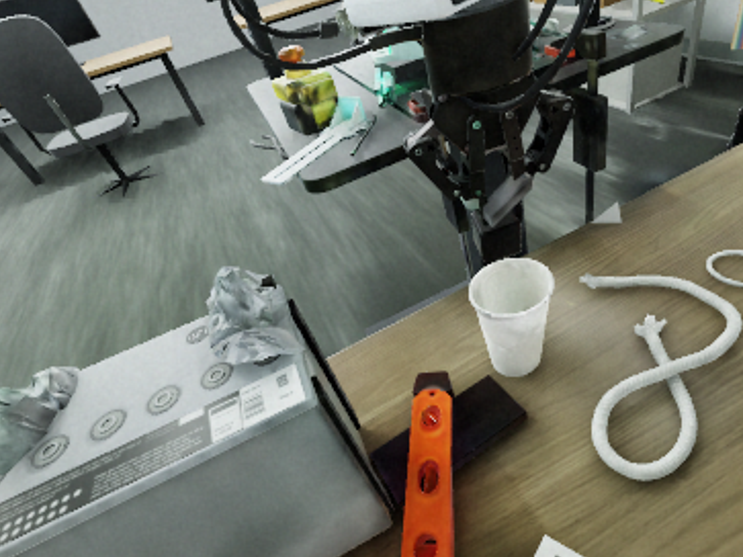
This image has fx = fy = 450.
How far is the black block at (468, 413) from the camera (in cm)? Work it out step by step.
True size ≈ 6.4 cm
Edge pixels: (456, 396), (491, 444)
Apparent size = √((491 − 456)² + (444 − 396)²) = 59 px
Distance = focal length × true size / apparent size = 450 × 6.4 / 59 = 48.8 cm
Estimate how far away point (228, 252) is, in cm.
209.2
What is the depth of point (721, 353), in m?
0.454
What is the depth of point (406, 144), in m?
0.350
